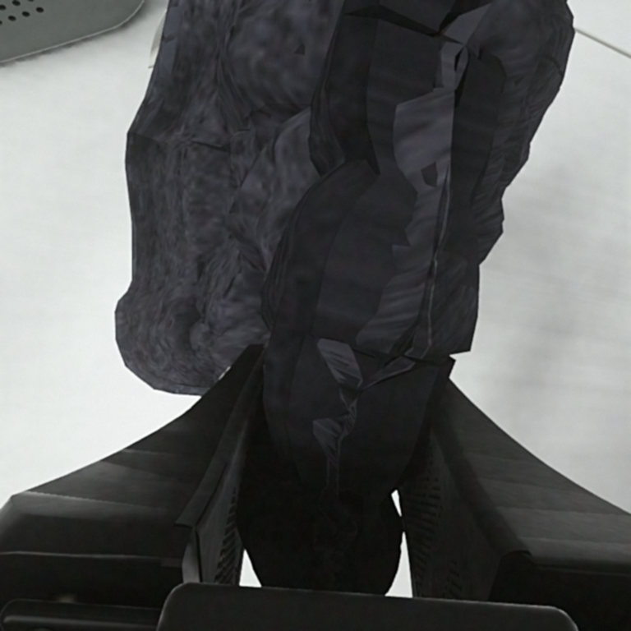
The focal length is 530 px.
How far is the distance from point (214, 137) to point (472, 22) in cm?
9.0

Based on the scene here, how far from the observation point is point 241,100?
0.428 ft

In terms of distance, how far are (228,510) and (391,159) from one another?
0.056 meters

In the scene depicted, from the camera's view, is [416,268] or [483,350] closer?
[416,268]

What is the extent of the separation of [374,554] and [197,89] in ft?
0.422

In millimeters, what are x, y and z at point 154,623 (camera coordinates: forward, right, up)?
(47, -14, -27)

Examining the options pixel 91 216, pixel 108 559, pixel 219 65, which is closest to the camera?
pixel 108 559

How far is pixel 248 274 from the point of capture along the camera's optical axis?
0.141 meters

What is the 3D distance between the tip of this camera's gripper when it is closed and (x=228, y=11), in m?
0.098

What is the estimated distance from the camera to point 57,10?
36.8 cm

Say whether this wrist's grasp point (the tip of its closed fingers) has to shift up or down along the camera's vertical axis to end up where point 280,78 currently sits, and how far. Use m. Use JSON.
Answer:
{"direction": "up", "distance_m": 0.064}

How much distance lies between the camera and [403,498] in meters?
0.107

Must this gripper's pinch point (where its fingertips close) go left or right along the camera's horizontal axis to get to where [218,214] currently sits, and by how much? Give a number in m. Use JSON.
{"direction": "left", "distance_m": 0.034}

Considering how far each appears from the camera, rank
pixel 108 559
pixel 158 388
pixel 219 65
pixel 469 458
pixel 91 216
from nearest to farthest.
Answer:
1. pixel 108 559
2. pixel 469 458
3. pixel 219 65
4. pixel 158 388
5. pixel 91 216

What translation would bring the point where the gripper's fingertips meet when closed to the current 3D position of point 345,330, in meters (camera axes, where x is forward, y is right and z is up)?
(-0.043, 0.000, 0.012)

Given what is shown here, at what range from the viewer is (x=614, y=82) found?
1.132 feet

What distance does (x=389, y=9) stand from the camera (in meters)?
0.080

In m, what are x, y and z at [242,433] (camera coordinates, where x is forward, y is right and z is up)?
(0.084, -0.011, -0.019)

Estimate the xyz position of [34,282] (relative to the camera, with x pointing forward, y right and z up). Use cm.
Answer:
(36.6, -19.2, 2.3)

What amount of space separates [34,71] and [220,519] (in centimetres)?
44.5

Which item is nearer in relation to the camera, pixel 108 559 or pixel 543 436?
pixel 108 559

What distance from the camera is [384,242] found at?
0.266ft

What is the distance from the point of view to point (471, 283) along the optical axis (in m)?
0.091

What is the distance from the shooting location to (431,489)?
0.087m

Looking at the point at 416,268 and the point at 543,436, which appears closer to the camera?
the point at 416,268

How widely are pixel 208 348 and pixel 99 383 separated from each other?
0.223 metres
